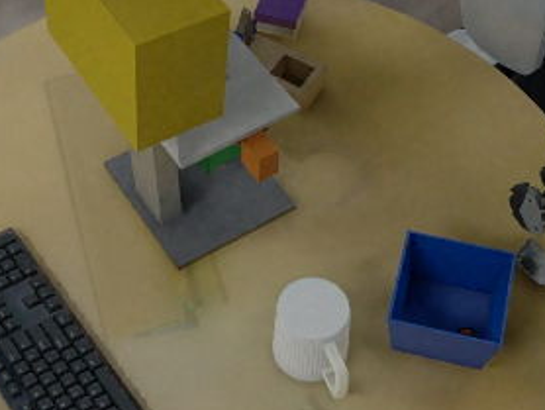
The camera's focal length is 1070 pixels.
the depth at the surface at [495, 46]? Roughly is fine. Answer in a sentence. It's about 5 ft away.
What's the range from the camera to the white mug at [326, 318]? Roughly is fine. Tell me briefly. Somewhere near 4 ft.
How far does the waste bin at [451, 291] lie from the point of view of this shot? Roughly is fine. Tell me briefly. Around 4 ft.
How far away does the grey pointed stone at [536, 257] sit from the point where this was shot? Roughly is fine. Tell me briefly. Roughly 4 ft from the viewpoint.
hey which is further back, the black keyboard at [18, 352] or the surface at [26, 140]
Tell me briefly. Looks like the surface at [26, 140].
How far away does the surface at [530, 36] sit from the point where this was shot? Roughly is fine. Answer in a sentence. Its depth is about 5 ft.
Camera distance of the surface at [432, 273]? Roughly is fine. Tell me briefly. Depth: 4 ft.
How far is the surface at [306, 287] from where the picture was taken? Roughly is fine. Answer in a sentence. The depth is 4 ft.
